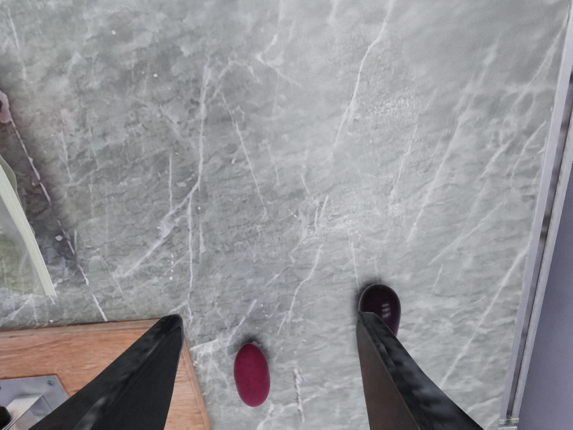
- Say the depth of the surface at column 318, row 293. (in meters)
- 0.276 meters.
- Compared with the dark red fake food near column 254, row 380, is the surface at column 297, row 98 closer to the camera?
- Yes.
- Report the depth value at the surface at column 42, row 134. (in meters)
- 0.227 meters.
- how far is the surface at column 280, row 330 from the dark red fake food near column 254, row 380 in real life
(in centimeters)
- 5.9 centimeters.
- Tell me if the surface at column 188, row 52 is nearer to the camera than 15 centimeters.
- No.
